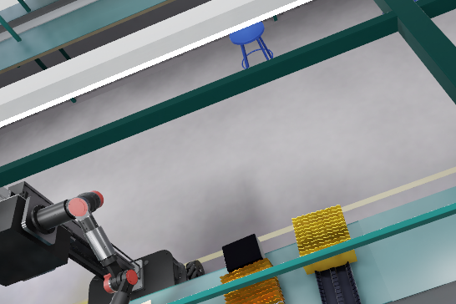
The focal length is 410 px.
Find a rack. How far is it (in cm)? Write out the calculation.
Pixel: (339, 300)
Edges: (320, 299), (357, 289)
Span in pixels = √((357 - 320)² + (299 - 289)²) = 38 px
Actual span ≈ 14.0 cm
Distance = focal length · actual span / span in pixels = 410 · 14.0 / 38 = 151.1 cm
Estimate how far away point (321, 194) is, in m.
2.775
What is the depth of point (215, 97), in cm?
66.8
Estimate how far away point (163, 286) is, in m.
2.328
